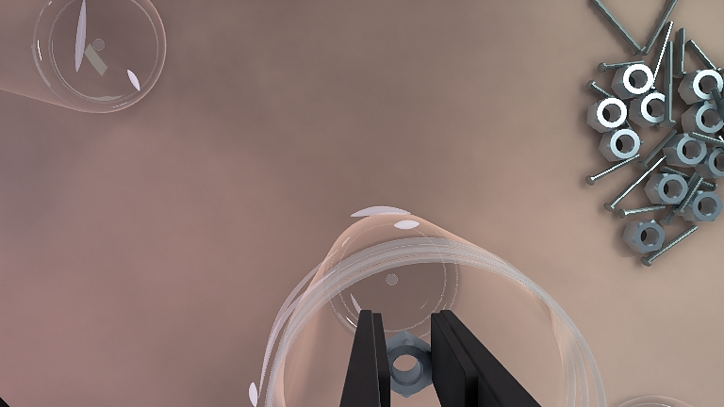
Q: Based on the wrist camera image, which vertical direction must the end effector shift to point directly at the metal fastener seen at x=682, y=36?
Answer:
up
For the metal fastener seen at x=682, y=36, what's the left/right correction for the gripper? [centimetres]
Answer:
17.4 right
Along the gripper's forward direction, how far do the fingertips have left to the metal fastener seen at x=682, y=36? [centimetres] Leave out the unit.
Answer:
9.4
